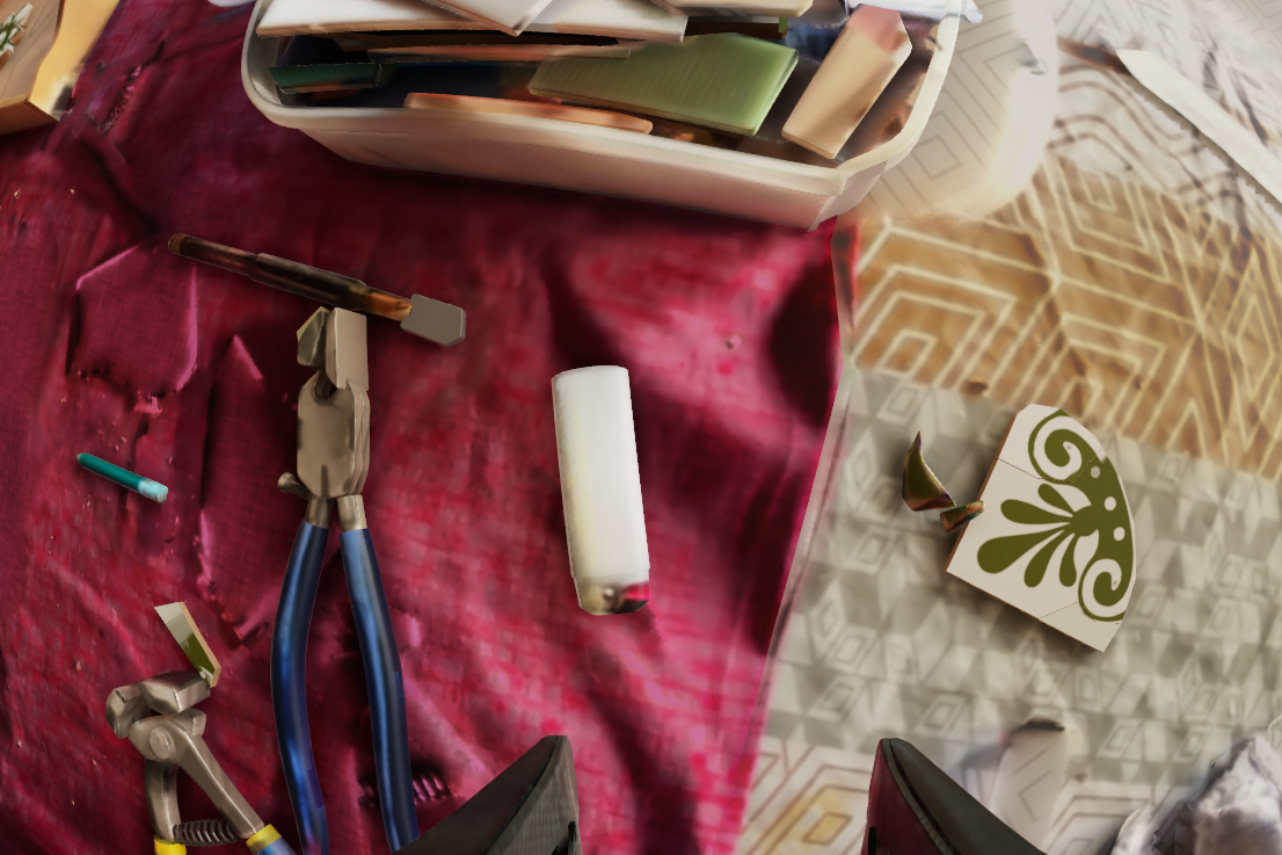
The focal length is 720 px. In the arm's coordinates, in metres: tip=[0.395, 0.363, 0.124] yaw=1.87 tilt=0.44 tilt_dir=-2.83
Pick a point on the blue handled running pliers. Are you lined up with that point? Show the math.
Blue handled running pliers: at (328, 352)
Spot straight below the gripper: (721, 637)
Offset right in the picture ~ -0.130 m
Offset up in the picture ~ 0.088 m
Picture right, in the arm's axes = (cos(yaw), sin(yaw)) = (cos(1.87), sin(1.87)) = (-0.295, 0.956)
Picture up, in the arm's axes = (-sin(yaw), cos(yaw)) = (-0.956, -0.295)
Move = offset right * picture right + offset up * picture up = -0.130 * (-0.295, 0.956) + 0.088 * (-0.956, -0.295) = (-0.046, -0.150) m
New position = tip + move = (0.395, 0.363) + (-0.046, -0.150) = (0.349, 0.213) m
Length of the move = sqrt((-0.046)**2 + (-0.150)**2) = 0.157 m
Lined up (within 0.02 m)? 0.157 >= 0.02, so no
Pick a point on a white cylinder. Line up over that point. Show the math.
White cylinder: at (605, 486)
Spot straight below the gripper: (721, 637)
Offset right in the picture ~ -0.036 m
Offset up in the picture ~ 0.047 m
Picture right, in the arm's axes = (cos(yaw), sin(yaw)) = (cos(1.87), sin(1.87)) = (-0.295, 0.956)
Picture up, in the arm's axes = (-sin(yaw), cos(yaw)) = (-0.956, -0.295)
Move = offset right * picture right + offset up * picture up = -0.036 * (-0.295, 0.956) + 0.047 * (-0.956, -0.295) = (-0.034, -0.048) m
New position = tip + move = (0.395, 0.363) + (-0.034, -0.048) = (0.361, 0.315) m
Length of the move = sqrt((-0.034)**2 + (-0.048)**2) = 0.059 m
Lined up before the move (within 0.02 m)? 0.059 >= 0.02, so no
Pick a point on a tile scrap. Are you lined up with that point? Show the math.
Tile scrap: at (742, 78)
Spot straight below the gripper: (721, 637)
Offset right in the picture ~ 0.005 m
Offset up in the picture ~ 0.161 m
Picture right, in the arm's axes = (cos(yaw), sin(yaw)) = (cos(1.87), sin(1.87)) = (-0.295, 0.956)
Picture up, in the arm's axes = (-sin(yaw), cos(yaw)) = (-0.956, -0.295)
Move = offset right * picture right + offset up * picture up = 0.005 * (-0.295, 0.956) + 0.161 * (-0.956, -0.295) = (-0.155, -0.043) m
New position = tip + move = (0.395, 0.363) + (-0.155, -0.043) = (0.240, 0.320) m
Length of the move = sqrt((-0.155)**2 + (-0.043)**2) = 0.161 m
Lined up (within 0.02 m)? 0.161 >= 0.02, so no
